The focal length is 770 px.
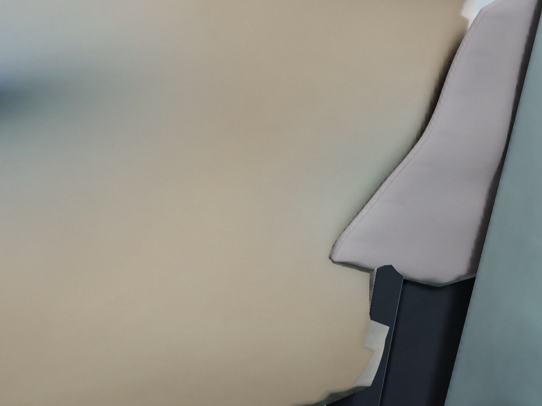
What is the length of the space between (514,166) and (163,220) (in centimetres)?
13.9

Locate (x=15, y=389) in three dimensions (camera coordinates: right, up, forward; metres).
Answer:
(-0.070, -0.051, 0.210)

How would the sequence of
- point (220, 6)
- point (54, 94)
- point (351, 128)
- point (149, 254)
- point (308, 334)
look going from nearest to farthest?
point (54, 94) < point (220, 6) < point (149, 254) < point (351, 128) < point (308, 334)

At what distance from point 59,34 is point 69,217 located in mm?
54

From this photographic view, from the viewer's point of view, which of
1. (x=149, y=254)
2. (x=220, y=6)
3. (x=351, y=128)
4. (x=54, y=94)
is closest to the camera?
(x=54, y=94)

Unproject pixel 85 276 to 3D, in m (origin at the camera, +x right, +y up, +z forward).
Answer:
(-0.052, -0.021, 0.215)

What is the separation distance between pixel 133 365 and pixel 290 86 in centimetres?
9.7

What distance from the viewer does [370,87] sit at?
0.254 meters

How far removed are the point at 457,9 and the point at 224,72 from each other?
0.097 meters

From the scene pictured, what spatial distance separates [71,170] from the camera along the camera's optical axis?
202mm

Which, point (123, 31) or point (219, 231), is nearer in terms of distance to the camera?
point (123, 31)

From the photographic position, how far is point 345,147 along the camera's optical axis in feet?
0.851

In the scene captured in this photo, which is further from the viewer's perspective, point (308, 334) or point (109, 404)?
point (308, 334)

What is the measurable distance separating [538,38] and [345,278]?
0.353 ft

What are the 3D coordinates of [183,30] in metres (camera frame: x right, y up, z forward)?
(-0.023, 0.045, 0.202)

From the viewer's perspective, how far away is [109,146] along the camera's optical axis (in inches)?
8.11

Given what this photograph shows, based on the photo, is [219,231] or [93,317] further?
[219,231]

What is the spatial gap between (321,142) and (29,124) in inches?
3.97

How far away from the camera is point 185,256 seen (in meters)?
0.237

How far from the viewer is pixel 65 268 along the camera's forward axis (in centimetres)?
21.0

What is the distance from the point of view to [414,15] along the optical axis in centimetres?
25.5

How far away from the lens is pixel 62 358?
0.217m

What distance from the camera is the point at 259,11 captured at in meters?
0.216
